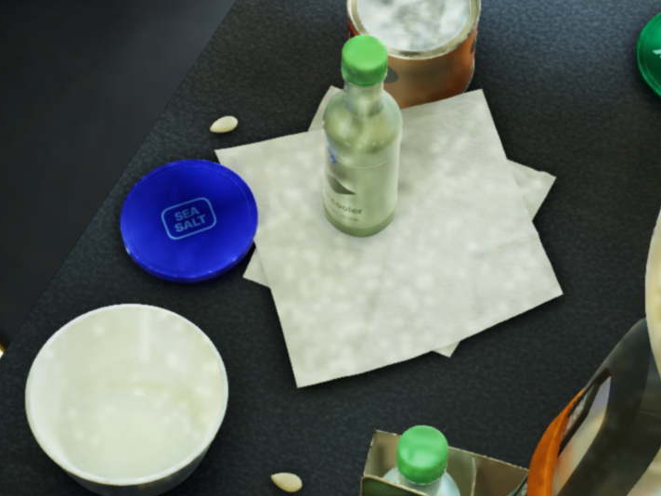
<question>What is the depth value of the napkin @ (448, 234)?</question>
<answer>1.35 metres</answer>
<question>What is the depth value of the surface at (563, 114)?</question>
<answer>1.40 metres</answer>
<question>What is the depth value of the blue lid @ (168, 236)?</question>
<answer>1.35 metres</answer>
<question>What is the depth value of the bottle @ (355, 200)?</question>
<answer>1.31 metres</answer>
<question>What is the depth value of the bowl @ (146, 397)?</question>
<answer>1.29 metres</answer>
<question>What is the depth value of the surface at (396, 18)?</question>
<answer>1.37 metres</answer>
